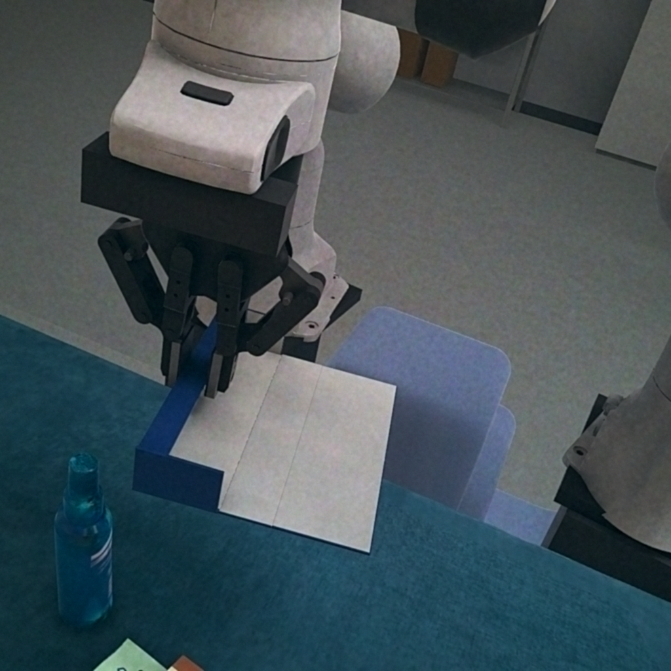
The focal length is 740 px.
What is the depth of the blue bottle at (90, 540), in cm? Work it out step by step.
Physical size ~ 3.6 cm
Opposite edges: (55, 540), (111, 540)
Size in pixels = 111 - 55 = 56 px
Distance = focal length * physical size / size in pixels = 740 * 3.6 / 56 = 47.6 cm
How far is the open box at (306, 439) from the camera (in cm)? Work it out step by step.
Physical size ~ 14.5 cm
Opposite edges: (165, 400), (385, 461)
Size in pixels = sqrt((385 - 165)**2 + (461 - 400)**2) = 228 px
Distance = focal length * physical size / size in pixels = 740 * 14.5 / 228 = 47.1 cm
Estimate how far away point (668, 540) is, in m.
0.701
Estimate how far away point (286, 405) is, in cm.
49.9
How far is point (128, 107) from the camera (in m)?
0.298
